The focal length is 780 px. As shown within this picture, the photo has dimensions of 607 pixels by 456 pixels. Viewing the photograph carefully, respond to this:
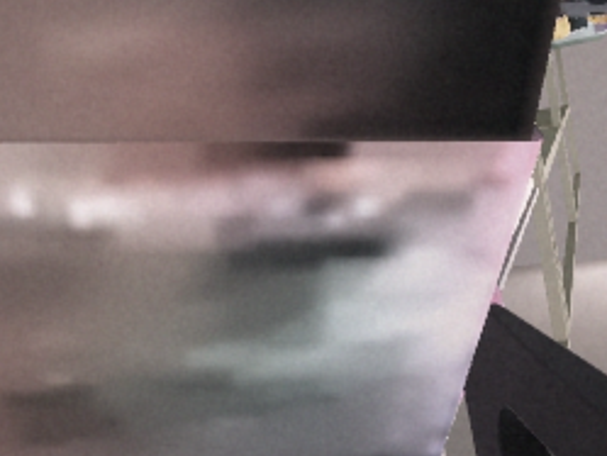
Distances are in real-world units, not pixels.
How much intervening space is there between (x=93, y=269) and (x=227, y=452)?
34 millimetres

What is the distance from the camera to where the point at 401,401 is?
0.096 m

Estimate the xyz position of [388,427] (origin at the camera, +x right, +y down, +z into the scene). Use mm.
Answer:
(10, 24, 99)

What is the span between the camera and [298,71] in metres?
0.066

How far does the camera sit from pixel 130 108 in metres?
0.066

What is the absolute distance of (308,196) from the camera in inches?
2.94

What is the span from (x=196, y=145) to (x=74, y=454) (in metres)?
0.049

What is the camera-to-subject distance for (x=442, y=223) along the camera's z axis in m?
0.079

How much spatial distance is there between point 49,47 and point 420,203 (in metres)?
0.037

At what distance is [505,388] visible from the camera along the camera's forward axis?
0.357ft

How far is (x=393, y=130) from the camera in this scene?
71mm

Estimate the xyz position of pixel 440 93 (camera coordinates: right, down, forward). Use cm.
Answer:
(1.1, -1.2, 6.9)

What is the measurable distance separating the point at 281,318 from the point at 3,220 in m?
0.031

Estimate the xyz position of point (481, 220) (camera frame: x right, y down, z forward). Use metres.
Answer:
(0.017, -0.001, 0.079)

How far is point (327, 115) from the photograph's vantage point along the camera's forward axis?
69 mm

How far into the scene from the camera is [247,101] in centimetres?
6.7
